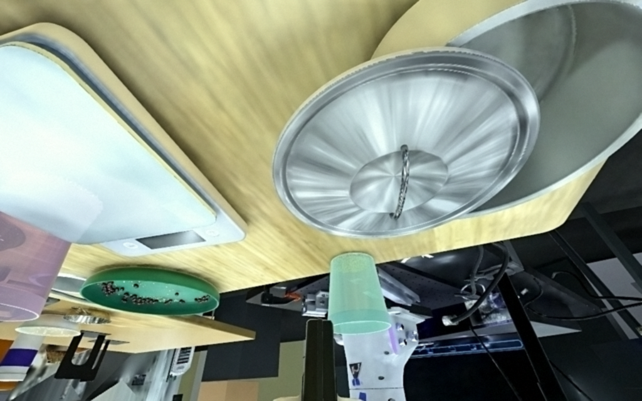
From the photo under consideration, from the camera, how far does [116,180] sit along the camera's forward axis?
16.9 centimetres

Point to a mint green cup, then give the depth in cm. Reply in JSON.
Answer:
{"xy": [366, 312], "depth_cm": 27.8}

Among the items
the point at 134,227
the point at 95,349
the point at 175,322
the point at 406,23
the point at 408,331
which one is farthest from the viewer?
the point at 95,349

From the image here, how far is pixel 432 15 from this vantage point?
0.327 feet

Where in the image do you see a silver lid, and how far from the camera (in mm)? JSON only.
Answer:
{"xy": [463, 118], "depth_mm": 96}

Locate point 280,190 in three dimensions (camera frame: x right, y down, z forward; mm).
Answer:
(-20, -5, 126)

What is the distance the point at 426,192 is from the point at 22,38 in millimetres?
194

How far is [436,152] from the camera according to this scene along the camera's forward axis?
105 mm

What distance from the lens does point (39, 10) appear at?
11.7cm

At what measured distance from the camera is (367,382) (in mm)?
493

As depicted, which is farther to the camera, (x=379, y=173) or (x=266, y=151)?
(x=266, y=151)

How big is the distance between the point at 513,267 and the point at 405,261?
24.8 cm

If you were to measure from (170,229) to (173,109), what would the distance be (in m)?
0.11

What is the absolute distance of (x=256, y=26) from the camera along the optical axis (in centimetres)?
12.5

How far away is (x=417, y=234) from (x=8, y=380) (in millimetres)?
1476

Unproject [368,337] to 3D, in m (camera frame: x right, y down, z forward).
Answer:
(0.099, 0.284, 0.531)

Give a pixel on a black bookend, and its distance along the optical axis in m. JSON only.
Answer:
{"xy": [66, 369], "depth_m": 0.958}

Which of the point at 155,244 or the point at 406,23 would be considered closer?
the point at 406,23

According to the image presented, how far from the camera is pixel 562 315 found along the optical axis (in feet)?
2.49

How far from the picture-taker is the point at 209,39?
12.9 centimetres
